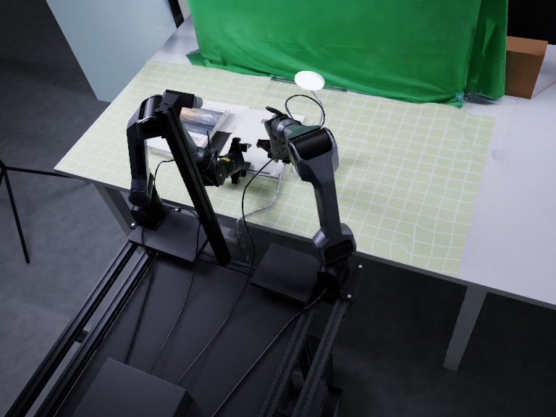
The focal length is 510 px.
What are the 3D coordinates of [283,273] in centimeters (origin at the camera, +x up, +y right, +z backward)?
(-17.5, 1.5, -138.2)

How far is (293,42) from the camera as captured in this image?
1770 millimetres

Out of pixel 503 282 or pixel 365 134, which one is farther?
pixel 365 134

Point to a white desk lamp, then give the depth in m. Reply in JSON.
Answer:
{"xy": [307, 77], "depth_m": 1.375}

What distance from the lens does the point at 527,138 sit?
62.00 inches

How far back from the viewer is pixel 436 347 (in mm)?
1974

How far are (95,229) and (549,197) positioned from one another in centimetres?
202.7

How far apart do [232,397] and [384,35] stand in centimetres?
114.8

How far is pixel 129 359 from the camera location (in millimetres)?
1338

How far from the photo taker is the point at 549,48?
181.6 centimetres

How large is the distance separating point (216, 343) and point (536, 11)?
4.510 feet

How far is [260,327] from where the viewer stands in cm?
134.4

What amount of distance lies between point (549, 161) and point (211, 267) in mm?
1041

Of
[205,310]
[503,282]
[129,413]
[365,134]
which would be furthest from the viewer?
[365,134]

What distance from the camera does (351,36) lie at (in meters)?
1.654

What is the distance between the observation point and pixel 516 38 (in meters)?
1.606

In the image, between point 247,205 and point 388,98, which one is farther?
point 388,98

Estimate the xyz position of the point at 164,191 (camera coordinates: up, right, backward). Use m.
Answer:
(0.054, -0.362, -1.638)
